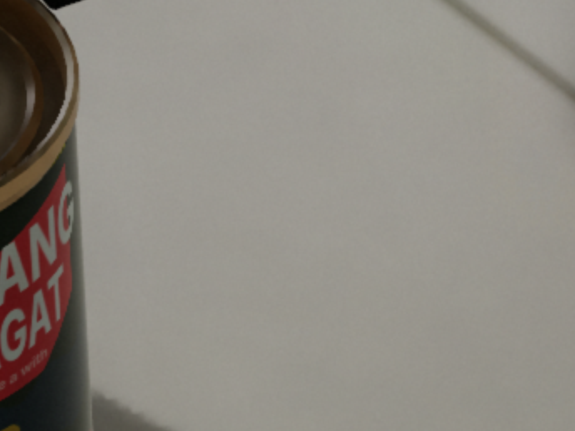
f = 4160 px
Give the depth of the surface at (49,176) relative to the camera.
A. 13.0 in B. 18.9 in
B.

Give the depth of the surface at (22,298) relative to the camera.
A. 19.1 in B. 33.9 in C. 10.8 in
A.

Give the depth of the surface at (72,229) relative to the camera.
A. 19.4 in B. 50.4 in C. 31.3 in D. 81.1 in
A.

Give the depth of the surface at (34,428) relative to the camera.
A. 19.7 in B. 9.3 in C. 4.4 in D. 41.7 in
A.

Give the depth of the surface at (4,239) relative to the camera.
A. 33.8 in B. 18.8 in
B.

